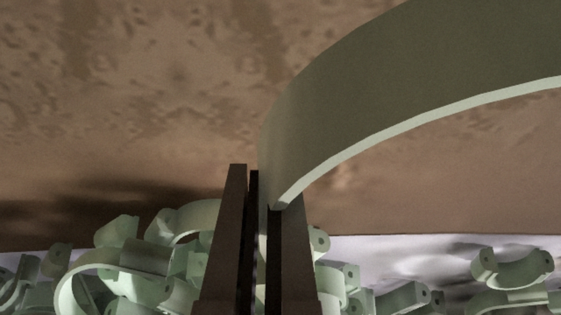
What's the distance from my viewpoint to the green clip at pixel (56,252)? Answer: 40.0 cm
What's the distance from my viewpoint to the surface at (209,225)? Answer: 34.2 cm
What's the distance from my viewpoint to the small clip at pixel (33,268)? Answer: 41.8 cm
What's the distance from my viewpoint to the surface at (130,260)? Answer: 34.3 cm
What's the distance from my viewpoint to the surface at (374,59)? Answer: 10.4 cm
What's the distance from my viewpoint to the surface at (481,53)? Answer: 9.2 cm
